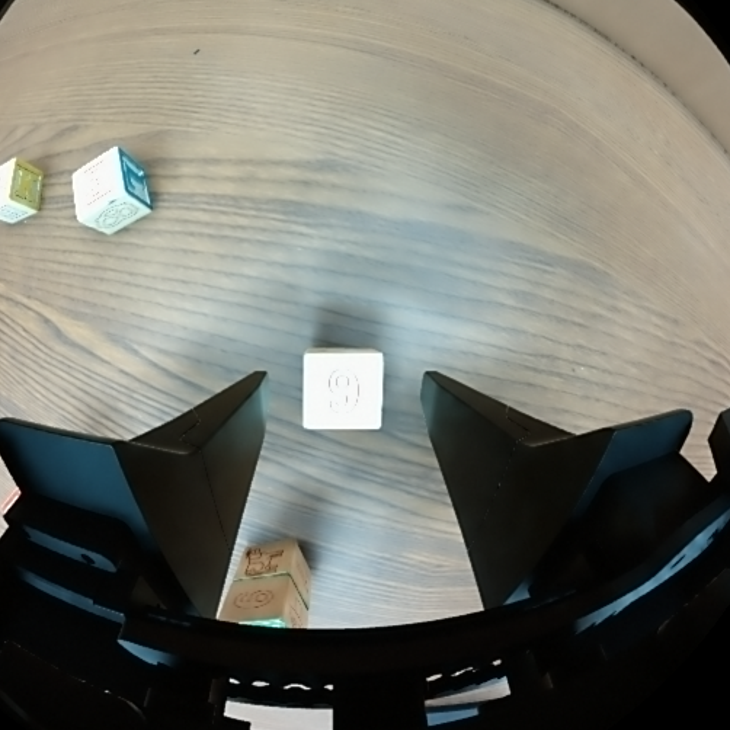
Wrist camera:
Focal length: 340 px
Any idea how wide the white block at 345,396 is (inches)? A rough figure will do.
1 in
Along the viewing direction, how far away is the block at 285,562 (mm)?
135 mm
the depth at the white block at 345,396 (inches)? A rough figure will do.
5 in
